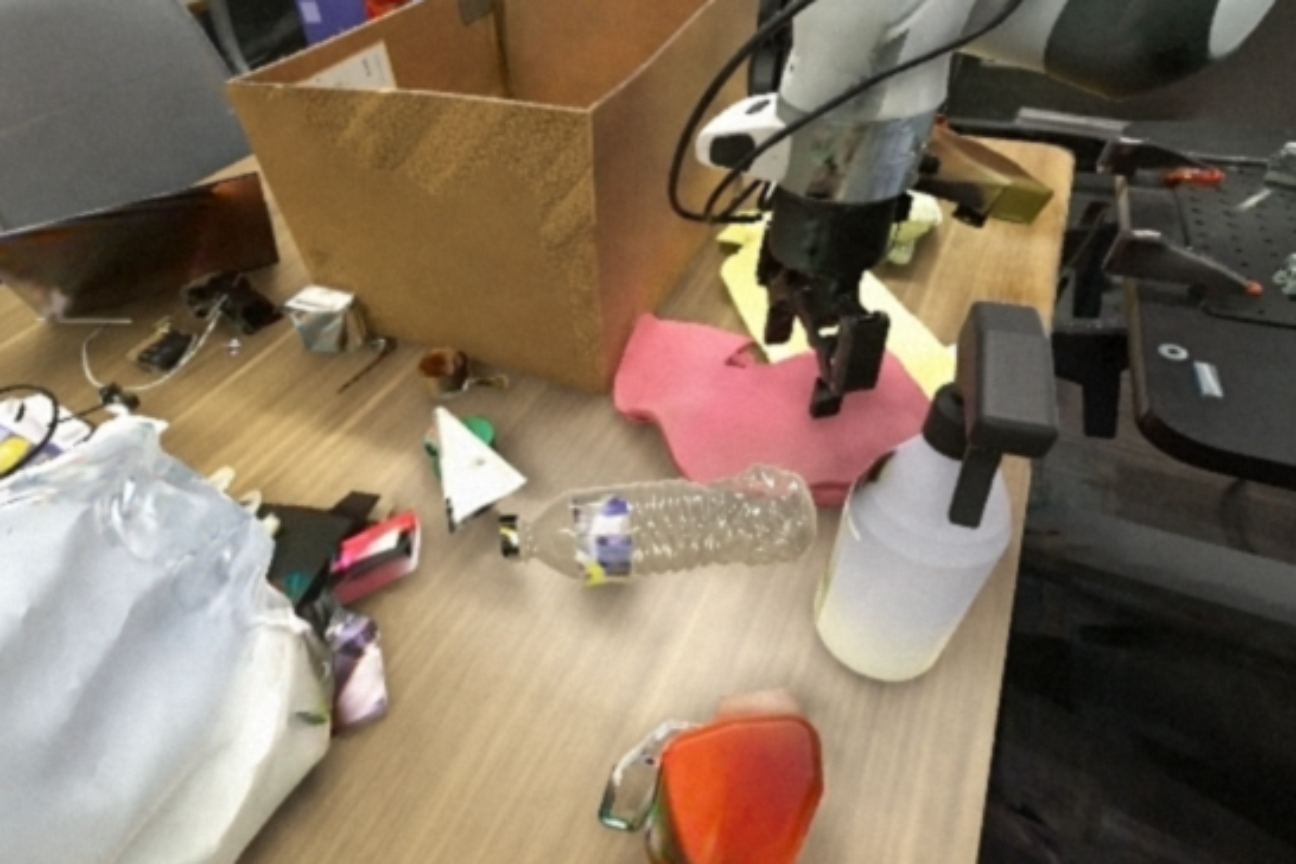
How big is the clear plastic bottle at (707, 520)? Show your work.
True size ≈ 20.0 cm
Opposite edges: (519, 545), (813, 507)
Size in pixels = sqrt((813 - 519)^2 + (545 - 507)^2) = 296 px
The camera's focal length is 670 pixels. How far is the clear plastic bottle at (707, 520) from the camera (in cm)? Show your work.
Distance from the camera = focal length * true size / size in pixels = 670 * 20.0 / 296 = 45.3 cm
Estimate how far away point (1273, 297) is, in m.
0.547
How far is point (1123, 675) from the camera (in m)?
1.075
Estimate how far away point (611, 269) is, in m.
0.566
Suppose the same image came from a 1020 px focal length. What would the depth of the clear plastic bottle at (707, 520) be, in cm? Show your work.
Distance from the camera = focal length * true size / size in pixels = 1020 * 20.0 / 296 = 68.9 cm
